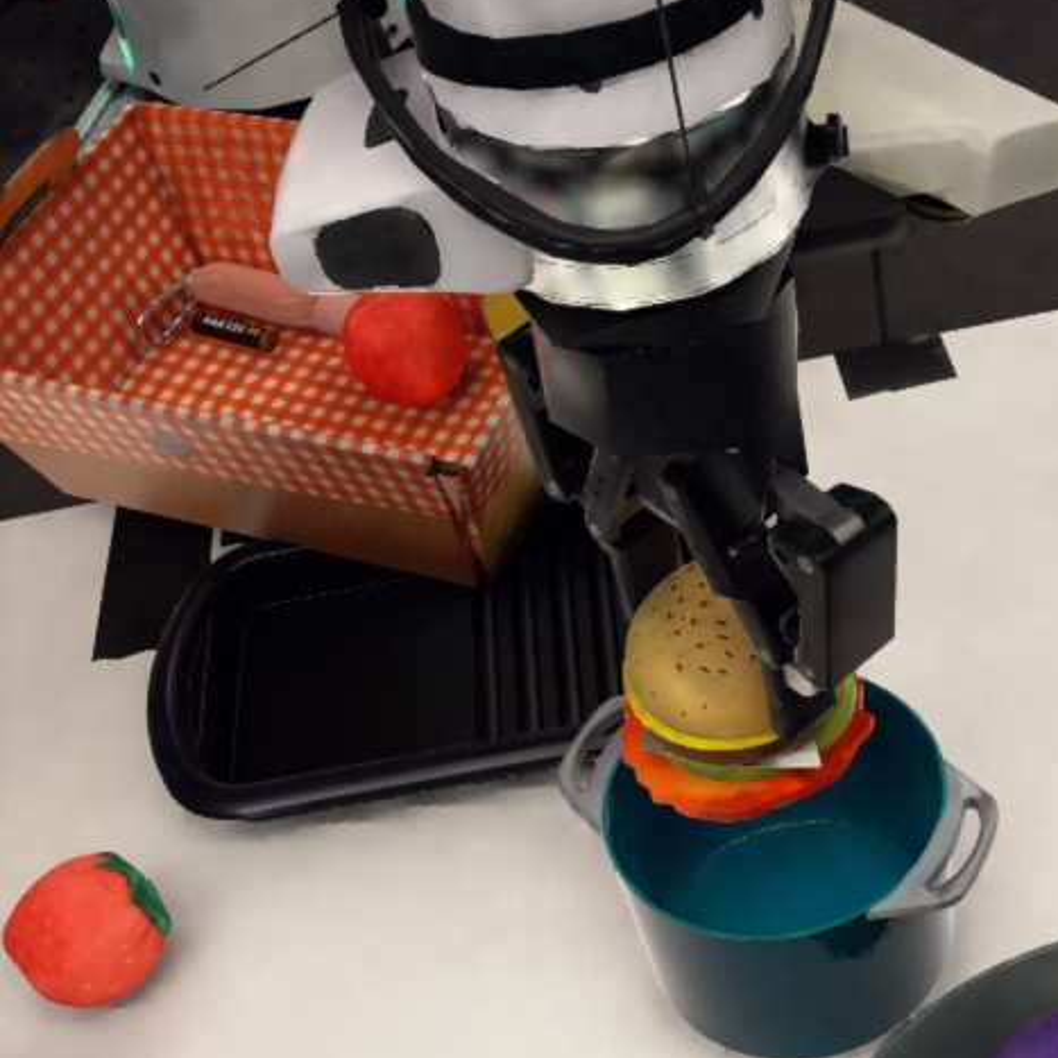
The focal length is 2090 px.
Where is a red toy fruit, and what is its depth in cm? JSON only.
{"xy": [64, 945], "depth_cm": 73.2}
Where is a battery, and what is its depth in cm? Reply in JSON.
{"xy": [205, 322], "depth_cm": 96.3}
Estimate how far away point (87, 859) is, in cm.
75.7
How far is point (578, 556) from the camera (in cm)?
89.3
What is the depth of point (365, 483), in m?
0.795
